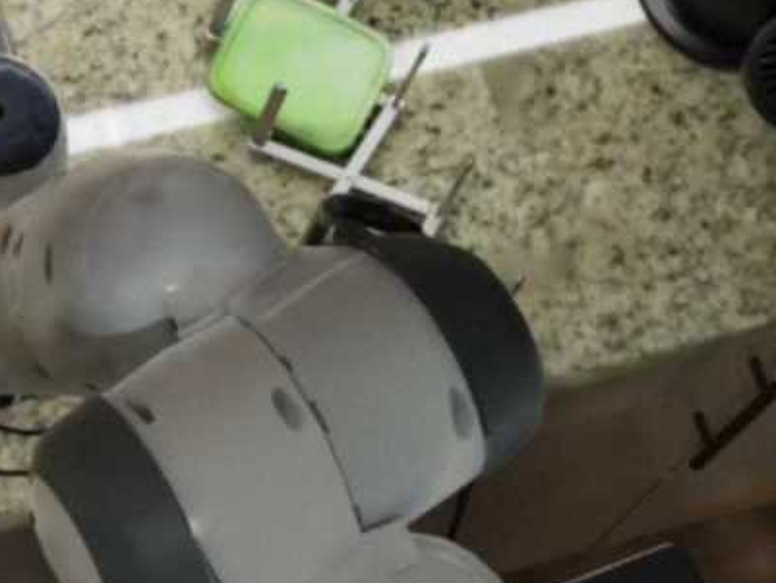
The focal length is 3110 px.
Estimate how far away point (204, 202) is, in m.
1.289
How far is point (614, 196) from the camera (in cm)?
212.6
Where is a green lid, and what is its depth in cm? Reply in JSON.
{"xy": [320, 101], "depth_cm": 211.5}
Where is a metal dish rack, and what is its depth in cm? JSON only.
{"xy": [225, 10], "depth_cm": 209.3}
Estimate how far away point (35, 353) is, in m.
1.391
